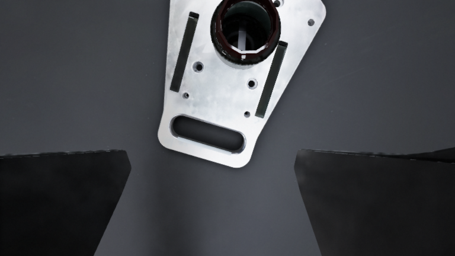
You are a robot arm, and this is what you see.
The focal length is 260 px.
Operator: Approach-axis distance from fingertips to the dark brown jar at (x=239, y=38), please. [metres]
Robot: Approximately 0.229 metres.
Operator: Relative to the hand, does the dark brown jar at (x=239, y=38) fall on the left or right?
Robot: It's right for the dark brown jar at (x=239, y=38).
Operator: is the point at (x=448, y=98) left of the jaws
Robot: no
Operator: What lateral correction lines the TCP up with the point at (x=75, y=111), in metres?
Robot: Approximately 0.197 metres left.
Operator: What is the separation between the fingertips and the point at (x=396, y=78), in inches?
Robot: It's 13.1 inches.
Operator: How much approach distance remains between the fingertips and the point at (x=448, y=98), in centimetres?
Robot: Around 21.5 centimetres forward.
